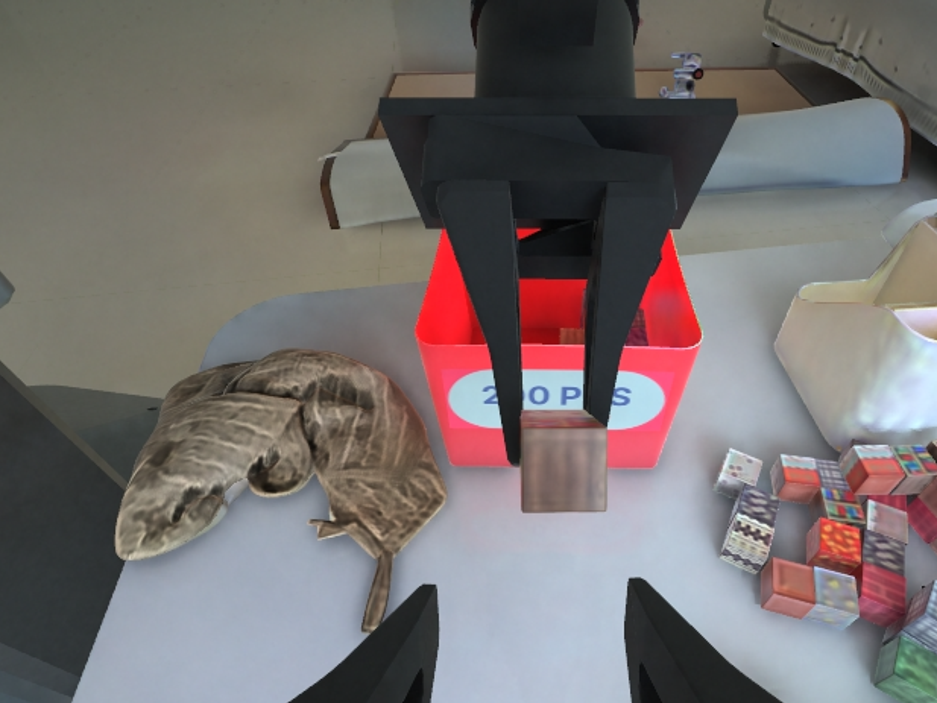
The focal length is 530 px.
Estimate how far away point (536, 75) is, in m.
0.159
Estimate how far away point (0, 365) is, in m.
0.298
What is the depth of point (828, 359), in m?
0.339
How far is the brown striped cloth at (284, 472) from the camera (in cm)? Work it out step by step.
True size ≈ 17.5 cm
Edge pixels: (153, 432), (432, 518)
Size in pixels = √((432 - 153)² + (518 - 432)²) = 292 px
Depth = focal length × true size / size in pixels = 530 × 17.5 / 292 = 31.8 cm
